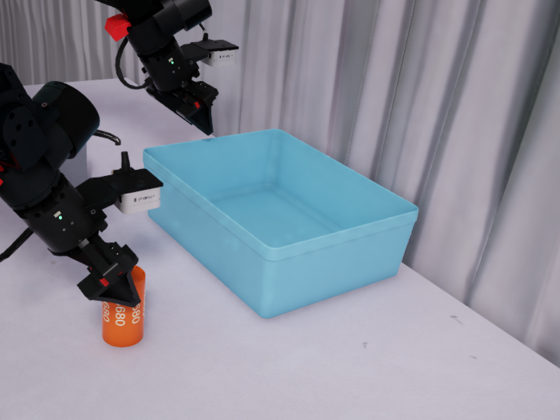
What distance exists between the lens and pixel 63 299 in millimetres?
857

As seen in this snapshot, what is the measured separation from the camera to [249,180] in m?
1.171

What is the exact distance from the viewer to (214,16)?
1326 millimetres

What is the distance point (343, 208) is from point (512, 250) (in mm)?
281

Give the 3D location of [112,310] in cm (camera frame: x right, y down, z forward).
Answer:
(-18.1, 10.8, 76.7)

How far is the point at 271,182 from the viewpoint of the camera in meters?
1.195

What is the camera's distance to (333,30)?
1066 millimetres

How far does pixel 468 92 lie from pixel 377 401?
1.288 feet

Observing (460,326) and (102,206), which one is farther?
(460,326)

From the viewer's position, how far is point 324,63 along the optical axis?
3.596 feet

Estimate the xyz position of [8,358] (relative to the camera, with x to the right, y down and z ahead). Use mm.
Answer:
(-287, 157, 751)

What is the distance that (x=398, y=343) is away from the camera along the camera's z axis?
85.2cm

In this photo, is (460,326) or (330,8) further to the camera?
(330,8)

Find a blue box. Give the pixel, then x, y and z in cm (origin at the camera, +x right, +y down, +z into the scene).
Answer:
(308, 238), at (4.2, 4.2, 105.2)

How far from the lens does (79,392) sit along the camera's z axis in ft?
2.351

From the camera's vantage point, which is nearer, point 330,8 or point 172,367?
point 172,367

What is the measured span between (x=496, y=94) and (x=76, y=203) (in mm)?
502

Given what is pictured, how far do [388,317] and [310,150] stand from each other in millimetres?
325
